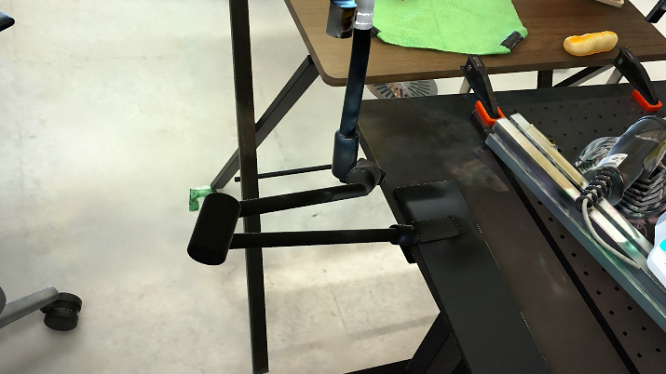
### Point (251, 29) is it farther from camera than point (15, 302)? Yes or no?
Yes.

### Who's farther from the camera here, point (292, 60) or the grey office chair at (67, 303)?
point (292, 60)

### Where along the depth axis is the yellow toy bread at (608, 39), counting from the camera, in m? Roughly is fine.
1.1

